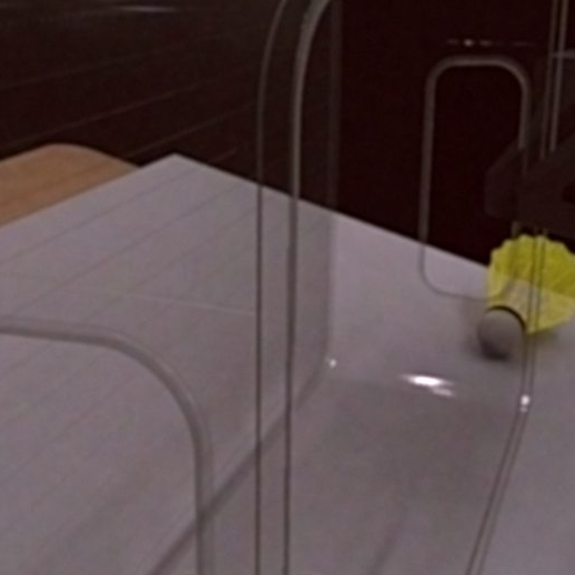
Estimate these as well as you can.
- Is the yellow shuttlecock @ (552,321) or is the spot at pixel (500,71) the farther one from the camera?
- That would be the spot at pixel (500,71).
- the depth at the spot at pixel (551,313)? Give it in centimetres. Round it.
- About 59 centimetres from the camera.
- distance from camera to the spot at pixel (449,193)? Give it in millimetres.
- About 1672 millimetres.
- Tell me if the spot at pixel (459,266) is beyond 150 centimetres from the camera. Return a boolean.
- false
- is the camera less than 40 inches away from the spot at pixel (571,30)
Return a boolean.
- false
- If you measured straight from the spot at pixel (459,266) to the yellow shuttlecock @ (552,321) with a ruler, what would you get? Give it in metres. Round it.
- I'd say 0.11 metres.
